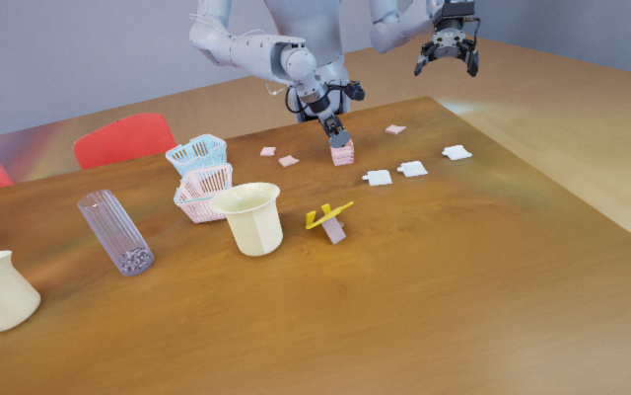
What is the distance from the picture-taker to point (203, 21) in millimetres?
932

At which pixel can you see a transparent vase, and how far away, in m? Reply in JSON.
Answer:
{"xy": [97, 207], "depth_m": 0.642}

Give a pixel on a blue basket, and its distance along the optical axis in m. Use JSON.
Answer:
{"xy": [182, 170], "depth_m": 0.994}

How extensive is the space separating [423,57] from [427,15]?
0.606ft

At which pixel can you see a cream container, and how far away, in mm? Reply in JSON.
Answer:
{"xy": [247, 222], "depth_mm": 685}

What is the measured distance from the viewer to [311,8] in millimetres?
1058

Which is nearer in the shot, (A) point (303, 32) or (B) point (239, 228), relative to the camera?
(B) point (239, 228)

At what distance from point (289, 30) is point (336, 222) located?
729 mm

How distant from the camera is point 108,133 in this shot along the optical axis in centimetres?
137.1

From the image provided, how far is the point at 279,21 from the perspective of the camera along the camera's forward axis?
1.104m

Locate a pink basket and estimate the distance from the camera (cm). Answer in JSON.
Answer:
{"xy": [197, 201], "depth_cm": 80.8}

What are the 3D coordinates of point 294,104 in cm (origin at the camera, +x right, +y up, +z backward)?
(-8.5, 37.6, -135.5)

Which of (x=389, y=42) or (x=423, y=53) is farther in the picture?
(x=389, y=42)

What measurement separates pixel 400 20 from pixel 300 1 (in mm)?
316

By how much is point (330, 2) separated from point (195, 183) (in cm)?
69.8

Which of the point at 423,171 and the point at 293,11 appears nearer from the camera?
the point at 423,171

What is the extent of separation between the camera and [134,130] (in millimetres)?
1406

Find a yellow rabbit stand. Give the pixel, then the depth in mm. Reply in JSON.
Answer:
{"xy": [335, 238], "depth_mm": 746}

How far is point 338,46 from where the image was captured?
1205mm

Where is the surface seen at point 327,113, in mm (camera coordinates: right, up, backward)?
(32, 222, -885)

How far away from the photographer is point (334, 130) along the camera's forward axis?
901 millimetres

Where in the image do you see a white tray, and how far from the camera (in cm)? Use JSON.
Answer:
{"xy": [409, 170], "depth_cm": 93.5}

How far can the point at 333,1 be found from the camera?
1.061 m
